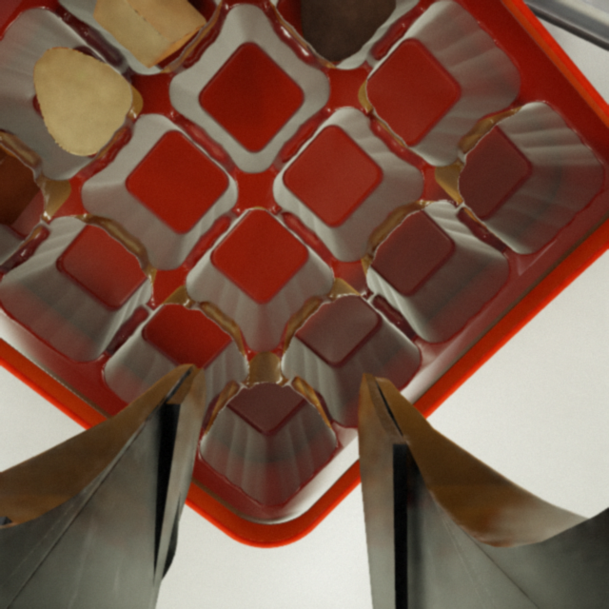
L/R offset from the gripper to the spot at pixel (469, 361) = 2.3 in to the right
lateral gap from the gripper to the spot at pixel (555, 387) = 4.4 in to the right
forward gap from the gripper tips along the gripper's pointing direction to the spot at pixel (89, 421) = 0.7 in
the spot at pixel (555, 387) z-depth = 10.7 in
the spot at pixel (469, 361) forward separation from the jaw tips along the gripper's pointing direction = 1.6 in
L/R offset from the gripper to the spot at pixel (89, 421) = 2.6 in to the left
